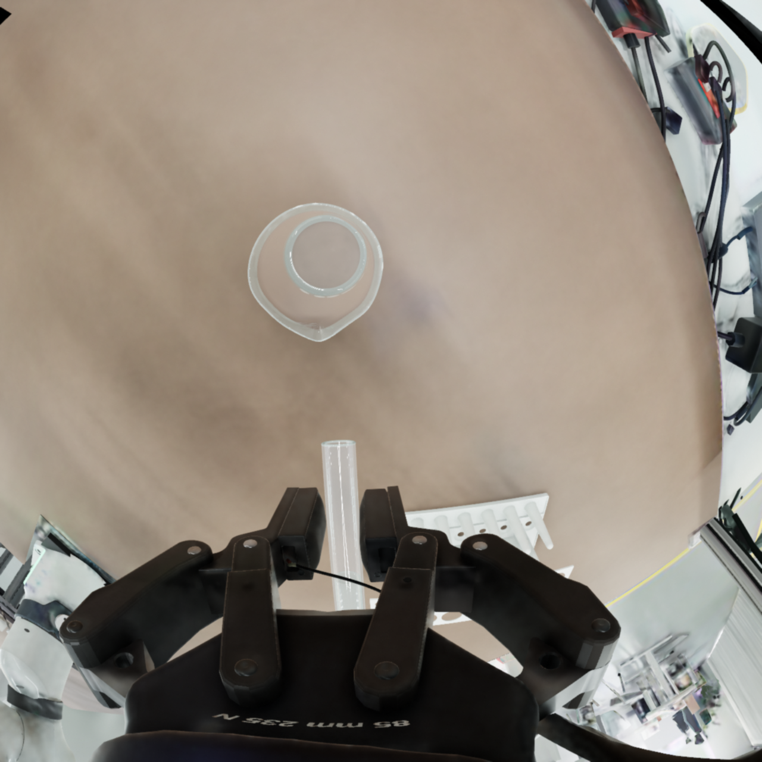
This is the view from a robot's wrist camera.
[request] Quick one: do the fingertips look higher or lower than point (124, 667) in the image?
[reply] higher
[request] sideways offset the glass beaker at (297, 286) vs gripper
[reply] left by 0.043 m
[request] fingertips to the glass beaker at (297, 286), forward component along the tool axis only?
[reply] 0.141 m
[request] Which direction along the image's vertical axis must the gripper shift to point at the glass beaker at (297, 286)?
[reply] up
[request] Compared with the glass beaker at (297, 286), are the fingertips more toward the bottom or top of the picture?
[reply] bottom
